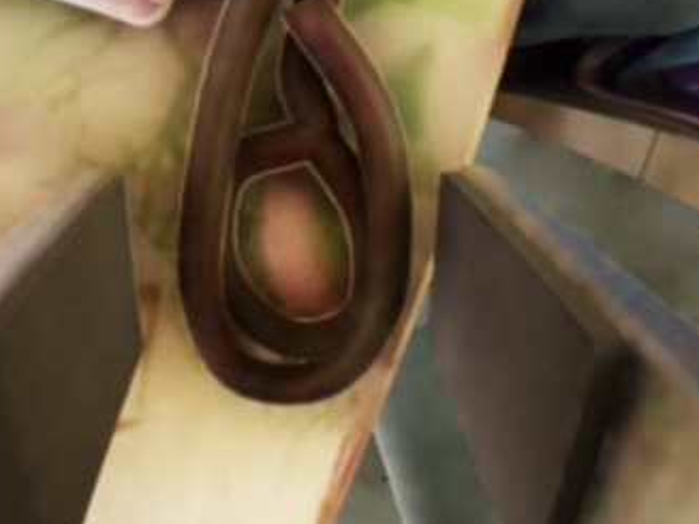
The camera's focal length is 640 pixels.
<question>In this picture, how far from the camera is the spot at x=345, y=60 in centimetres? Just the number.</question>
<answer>8.4</answer>
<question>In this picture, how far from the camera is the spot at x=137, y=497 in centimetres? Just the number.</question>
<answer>11.8</answer>
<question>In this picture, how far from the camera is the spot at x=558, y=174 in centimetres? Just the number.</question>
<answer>54.6</answer>
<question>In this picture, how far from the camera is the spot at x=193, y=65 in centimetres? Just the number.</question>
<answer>9.5</answer>
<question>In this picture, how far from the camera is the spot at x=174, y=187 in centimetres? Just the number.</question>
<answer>10.0</answer>
